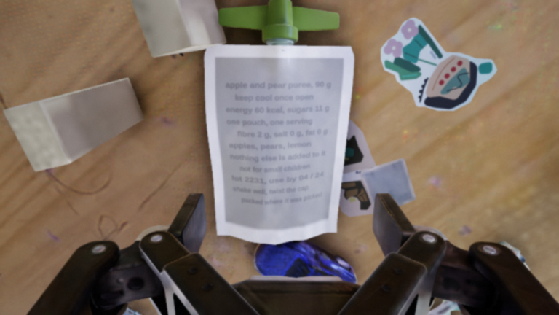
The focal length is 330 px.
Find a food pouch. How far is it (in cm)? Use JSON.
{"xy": [276, 85], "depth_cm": 17.2}
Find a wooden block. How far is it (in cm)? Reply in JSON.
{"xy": [113, 107], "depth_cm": 16.5}
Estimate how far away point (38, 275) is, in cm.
23.5
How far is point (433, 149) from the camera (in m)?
0.203
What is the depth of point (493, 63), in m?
0.185
